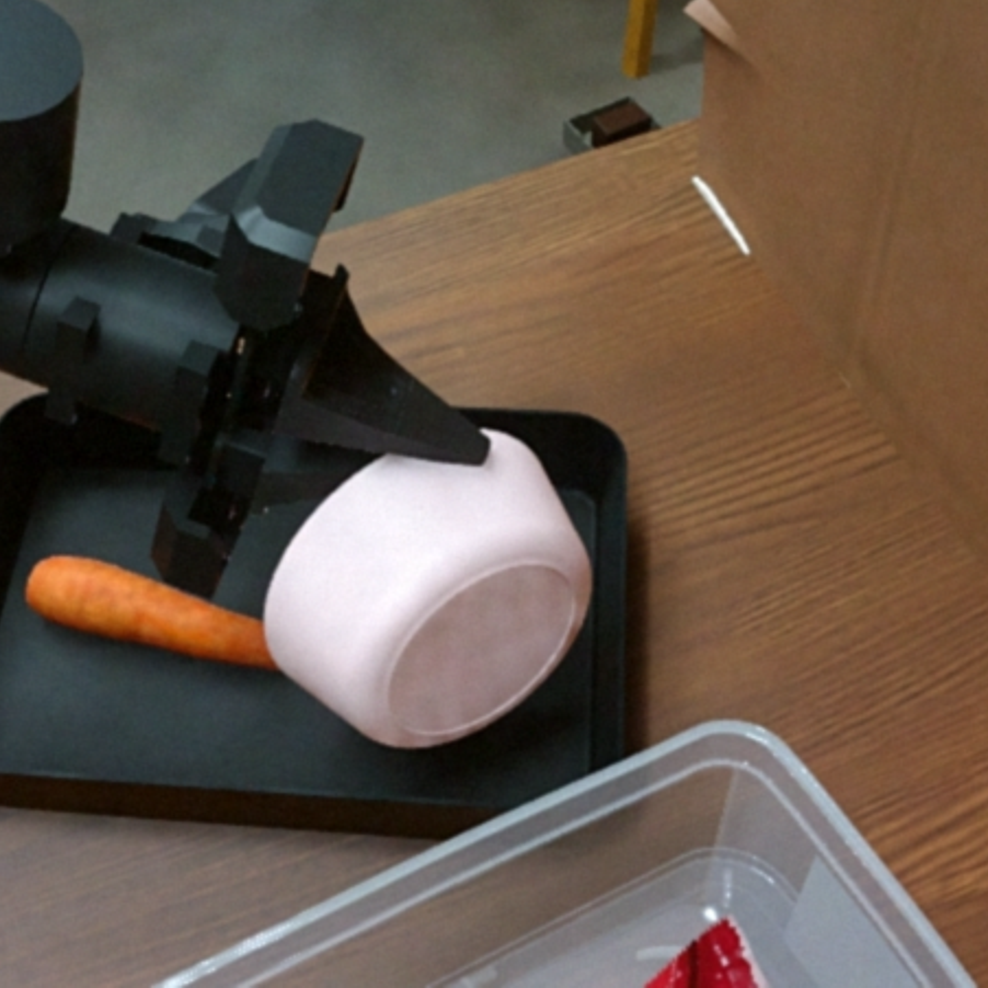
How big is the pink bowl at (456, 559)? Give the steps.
Actual size: about 10.9 cm
Opposite edges: (322, 703), (547, 477)
Size in pixels = sqrt((547 - 322)^2 + (703 - 477)^2) = 319 px
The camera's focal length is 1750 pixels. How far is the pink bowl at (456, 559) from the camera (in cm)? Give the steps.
Distance = focal length * actual size / size in pixels = 1750 * 10.9 / 319 = 59.8 cm
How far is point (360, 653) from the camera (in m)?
0.572
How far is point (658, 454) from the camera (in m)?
0.769
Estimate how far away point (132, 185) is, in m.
2.034
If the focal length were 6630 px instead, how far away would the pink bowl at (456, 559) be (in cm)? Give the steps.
Distance = focal length * actual size / size in pixels = 6630 * 10.9 / 319 = 226.5 cm
